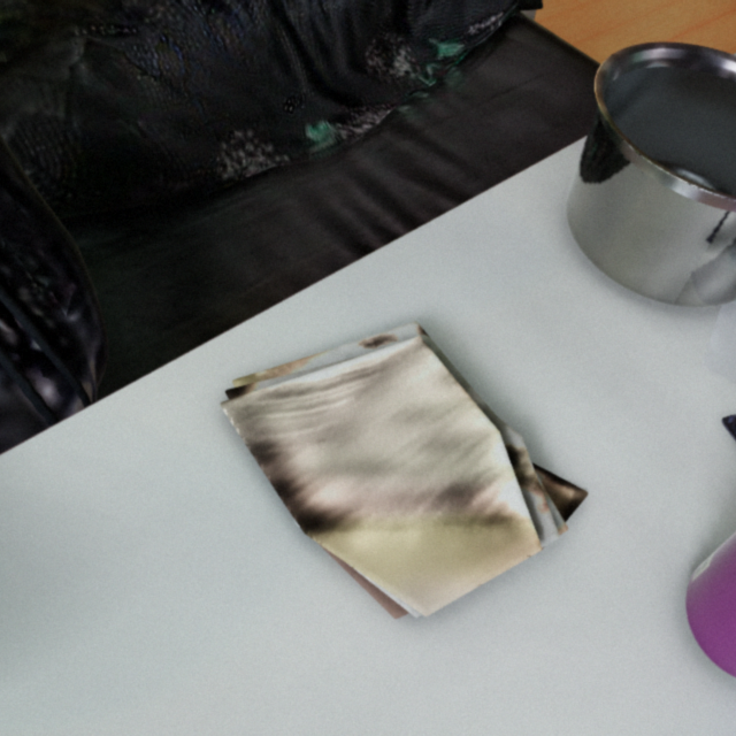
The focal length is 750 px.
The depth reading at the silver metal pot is 45.3 centimetres.
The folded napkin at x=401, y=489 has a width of 10.9 centimetres.
